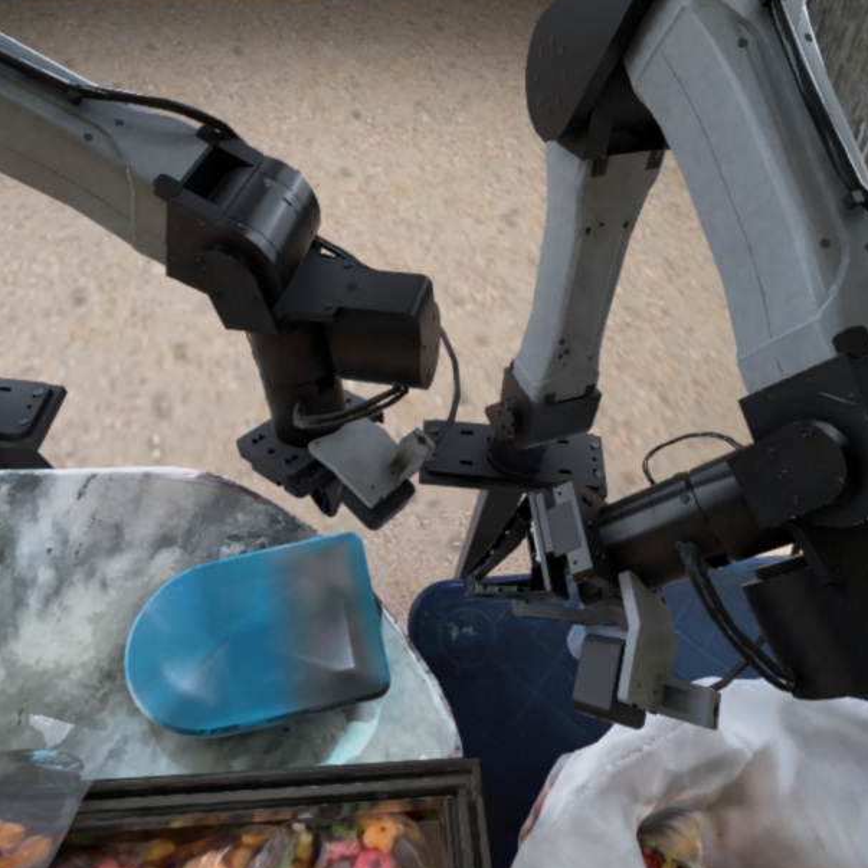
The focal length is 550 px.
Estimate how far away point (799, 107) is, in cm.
22.2
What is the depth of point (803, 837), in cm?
44.1
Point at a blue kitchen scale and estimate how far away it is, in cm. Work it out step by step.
Position in the image: (315, 649)
Edges: (125, 669), (377, 613)
Apparent size = sqrt((377 - 125)**2 + (669 - 613)**2) = 258 px
Actual size ~ 20.5 cm
Distance = focal length * actual size / apparent size = 550 * 20.5 / 258 = 43.7 cm
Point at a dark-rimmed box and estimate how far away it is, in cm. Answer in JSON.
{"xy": [262, 799], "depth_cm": 26.4}
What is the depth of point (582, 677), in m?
0.293
